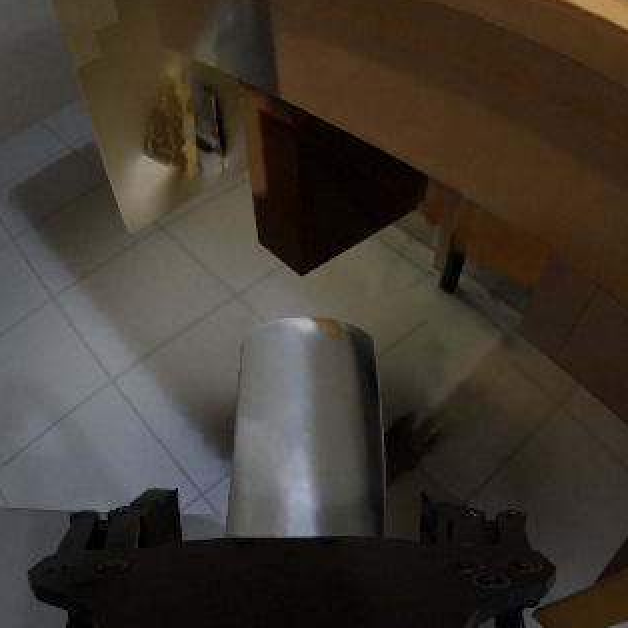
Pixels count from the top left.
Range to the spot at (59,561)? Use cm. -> about 7.7cm
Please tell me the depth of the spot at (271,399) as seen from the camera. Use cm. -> about 16.0cm
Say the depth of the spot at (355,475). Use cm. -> about 14.5cm
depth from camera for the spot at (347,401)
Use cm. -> about 15.9cm
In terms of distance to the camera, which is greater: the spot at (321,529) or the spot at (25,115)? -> the spot at (25,115)
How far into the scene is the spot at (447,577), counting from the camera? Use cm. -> about 7.2cm
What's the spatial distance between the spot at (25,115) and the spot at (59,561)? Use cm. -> about 200.9cm
